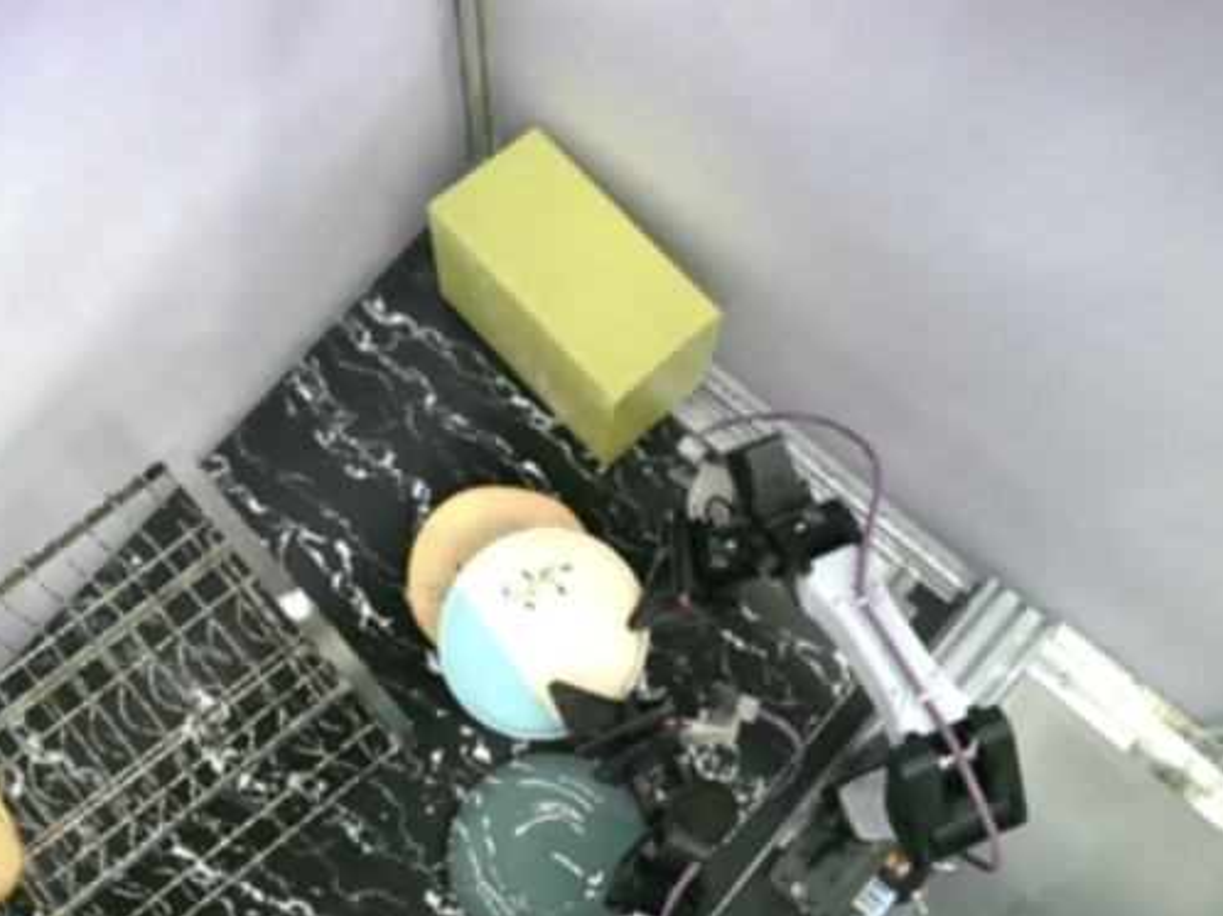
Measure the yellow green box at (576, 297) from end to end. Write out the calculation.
Physical span ≈ 32.9 cm
Edges: (464, 179), (677, 404)
Span in the image = sqrt((677 - 464)^2 + (404 - 179)^2) = 310 px
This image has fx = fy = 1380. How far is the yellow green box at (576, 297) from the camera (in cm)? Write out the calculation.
Distance = focal length * physical span / span in the image = 1380 * 32.9 / 310 = 146.5 cm
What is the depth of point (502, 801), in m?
1.453
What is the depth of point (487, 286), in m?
1.415
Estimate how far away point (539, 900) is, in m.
1.439
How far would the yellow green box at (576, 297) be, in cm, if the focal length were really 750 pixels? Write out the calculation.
Distance = focal length * physical span / span in the image = 750 * 32.9 / 310 = 79.6 cm
